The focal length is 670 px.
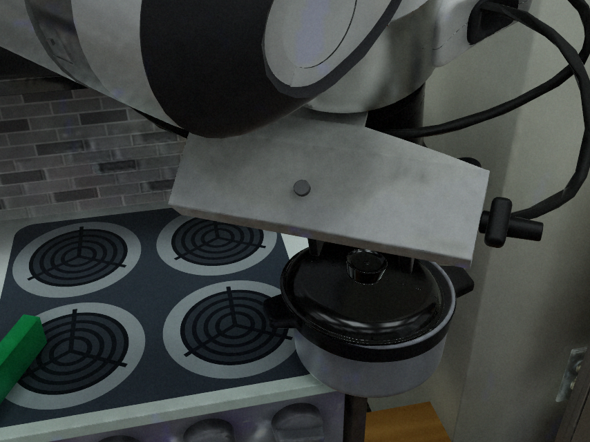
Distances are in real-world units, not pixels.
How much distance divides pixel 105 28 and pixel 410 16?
13.7 centimetres

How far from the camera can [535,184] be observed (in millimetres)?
821

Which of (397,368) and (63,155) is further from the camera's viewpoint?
(63,155)

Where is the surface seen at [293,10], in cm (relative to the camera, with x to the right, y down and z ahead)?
(0.0, -5.7, 18.3)

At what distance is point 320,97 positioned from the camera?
299mm

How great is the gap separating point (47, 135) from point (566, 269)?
689 millimetres

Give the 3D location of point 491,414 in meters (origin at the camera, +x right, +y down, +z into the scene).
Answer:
(0.316, 0.312, 1.073)

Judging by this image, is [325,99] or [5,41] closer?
[5,41]

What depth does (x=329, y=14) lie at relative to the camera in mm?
196

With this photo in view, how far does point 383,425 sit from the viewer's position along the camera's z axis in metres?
1.122

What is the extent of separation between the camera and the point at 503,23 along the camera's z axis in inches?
12.59

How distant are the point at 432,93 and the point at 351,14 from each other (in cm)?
79.4

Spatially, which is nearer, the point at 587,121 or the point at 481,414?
the point at 587,121

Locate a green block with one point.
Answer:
(5,360)

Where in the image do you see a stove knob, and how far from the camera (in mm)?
[204,434], 520 mm

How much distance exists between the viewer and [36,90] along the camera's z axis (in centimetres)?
50.0

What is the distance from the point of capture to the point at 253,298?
0.593 metres

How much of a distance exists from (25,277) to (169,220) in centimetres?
15.0

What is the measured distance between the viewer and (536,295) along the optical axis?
3.076 ft
